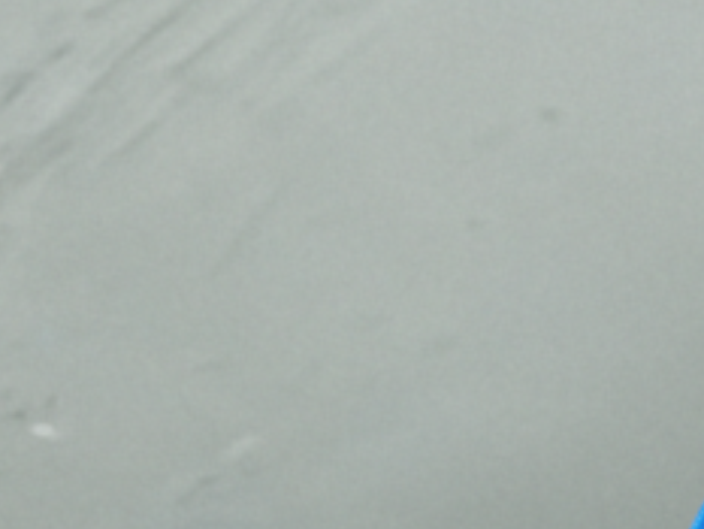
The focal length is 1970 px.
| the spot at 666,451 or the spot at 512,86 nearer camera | The spot at 512,86. |
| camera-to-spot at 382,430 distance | 81cm. |
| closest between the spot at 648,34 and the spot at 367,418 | The spot at 648,34. |
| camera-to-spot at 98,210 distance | 73cm. |
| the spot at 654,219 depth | 73cm. |
